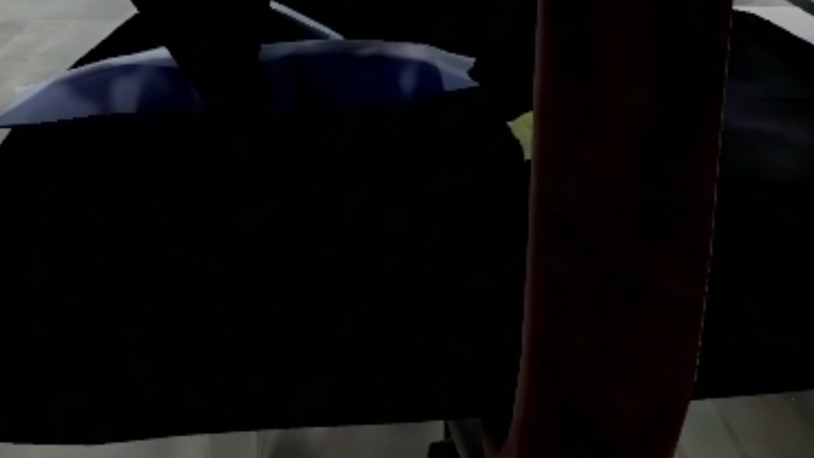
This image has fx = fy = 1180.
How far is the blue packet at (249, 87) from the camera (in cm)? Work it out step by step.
Actual size ~ 20.4 cm
Opposite edges: (15, 97), (470, 78)
Size in pixels = sqrt((470 - 15)**2 + (97 - 78)**2) = 455 px
Distance from the camera = focal length * actual size / size in pixels = 1180 * 20.4 / 455 = 52.9 cm
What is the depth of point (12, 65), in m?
2.26
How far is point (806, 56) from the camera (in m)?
0.78
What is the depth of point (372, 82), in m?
0.55
